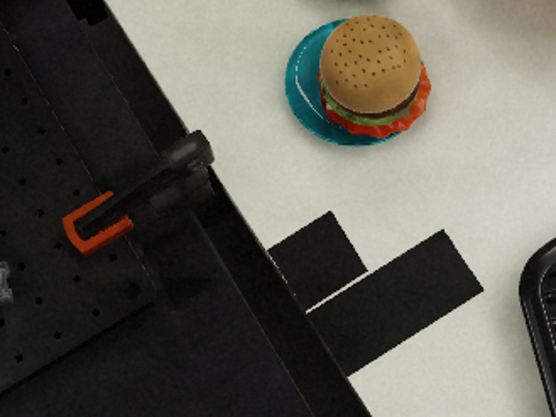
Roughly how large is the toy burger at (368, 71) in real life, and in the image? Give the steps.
Real size ≈ 8.4 cm
Edges: (350, 18), (389, 134)
Size in pixels = sqrt((389 - 350)^2 + (134 - 18)^2) = 122 px
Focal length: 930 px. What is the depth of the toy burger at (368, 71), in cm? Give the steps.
Depth = focal length * real size / size in pixels = 930 * 8.4 / 122 = 64.0 cm
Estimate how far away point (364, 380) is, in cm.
59.1
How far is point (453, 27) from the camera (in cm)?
68.3
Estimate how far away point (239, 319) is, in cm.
58.9
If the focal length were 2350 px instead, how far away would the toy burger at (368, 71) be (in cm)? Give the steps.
Depth = focal length * real size / size in pixels = 2350 * 8.4 / 122 = 161.8 cm
